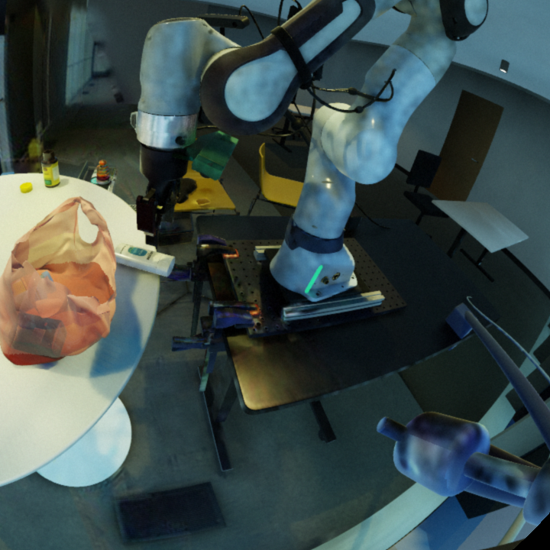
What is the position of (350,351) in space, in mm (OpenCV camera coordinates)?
(166, 169, 623)

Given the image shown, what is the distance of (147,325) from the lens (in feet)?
1.475

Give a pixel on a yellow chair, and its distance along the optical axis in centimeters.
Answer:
[276, 190], 176.6 centimeters

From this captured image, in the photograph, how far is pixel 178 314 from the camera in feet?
5.747

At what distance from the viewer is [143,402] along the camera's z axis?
4.209 feet

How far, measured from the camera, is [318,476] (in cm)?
124.4

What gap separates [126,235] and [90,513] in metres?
1.227

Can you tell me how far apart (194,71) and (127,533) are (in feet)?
5.015

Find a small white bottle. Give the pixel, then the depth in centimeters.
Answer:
(140,259), 51.3 centimeters

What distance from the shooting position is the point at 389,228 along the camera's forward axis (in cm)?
110.4

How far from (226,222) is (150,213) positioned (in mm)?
492

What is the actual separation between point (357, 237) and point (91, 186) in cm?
87.1

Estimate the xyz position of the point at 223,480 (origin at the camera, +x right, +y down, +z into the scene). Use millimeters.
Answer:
(-190, 957, 1125)

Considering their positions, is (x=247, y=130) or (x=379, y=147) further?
(x=379, y=147)

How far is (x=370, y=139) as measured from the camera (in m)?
0.385

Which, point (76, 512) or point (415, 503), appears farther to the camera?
point (415, 503)

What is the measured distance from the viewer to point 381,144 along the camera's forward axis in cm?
38.7

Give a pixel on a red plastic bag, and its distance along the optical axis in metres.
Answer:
[74, 318], 0.313 metres

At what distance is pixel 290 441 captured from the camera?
1.357m

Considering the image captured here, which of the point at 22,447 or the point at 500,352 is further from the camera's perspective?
the point at 500,352
